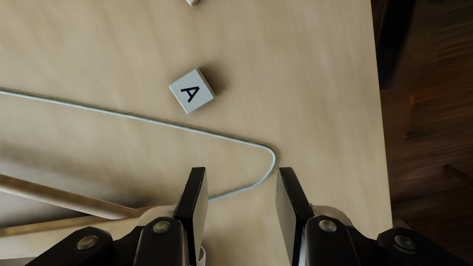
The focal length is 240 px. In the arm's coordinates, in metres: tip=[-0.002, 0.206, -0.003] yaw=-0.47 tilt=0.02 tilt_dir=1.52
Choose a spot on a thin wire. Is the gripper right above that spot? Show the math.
Thin wire: pixel (24, 95)
Going straight down, the gripper lands at: (240, 153)
Gap right in the picture ≈ -0.126 m
Gap up in the picture ≈ 0.037 m
Picture right, in the arm's axes = (cos(yaw), sin(yaw)) = (cos(-0.47), sin(-0.47)) = (0.892, -0.453)
Picture up, in the arm's axes = (-sin(yaw), cos(yaw)) = (0.453, 0.892)
Move = gap right · picture right + gap up · picture up = -0.126 · (0.892, -0.453) + 0.037 · (0.453, 0.892) = (-0.096, 0.090) m
Target = tip + move = (-0.002, 0.206) + (-0.096, 0.090) = (-0.098, 0.296) m
Distance to move = √((-0.096)² + 0.090²) = 0.132 m
Lined up (within 0.02 m)? 0.132 ≥ 0.02, so no
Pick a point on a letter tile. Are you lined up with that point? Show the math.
Letter tile: pixel (189, 89)
Going straight down, the gripper lands at: (240, 153)
Gap right in the picture ≈ -0.029 m
Gap up in the picture ≈ 0.040 m
Picture right, in the arm's axes = (cos(yaw), sin(yaw)) = (cos(-0.47), sin(-0.47)) = (0.892, -0.453)
Picture up, in the arm's axes = (-sin(yaw), cos(yaw)) = (0.453, 0.892)
Move = gap right · picture right + gap up · picture up = -0.029 · (0.892, -0.453) + 0.040 · (0.453, 0.892) = (-0.008, 0.049) m
Target = tip + move = (-0.002, 0.206) + (-0.008, 0.049) = (-0.010, 0.255) m
Distance to move = √((-0.008)² + 0.049²) = 0.050 m
Lined up (within 0.02 m)? 0.050 ≥ 0.02, so no
